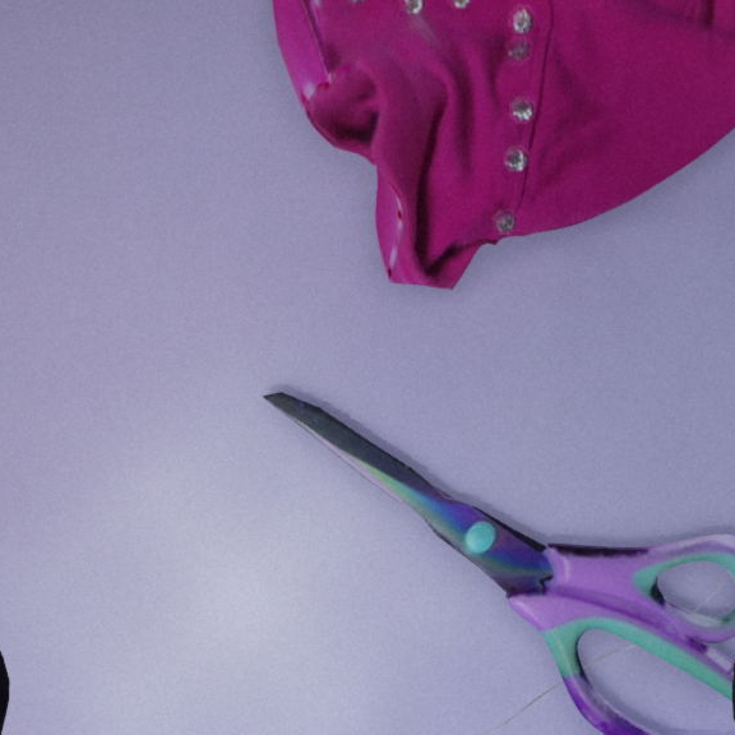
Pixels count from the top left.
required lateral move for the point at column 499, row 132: right
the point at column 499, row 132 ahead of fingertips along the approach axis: 19.0 cm
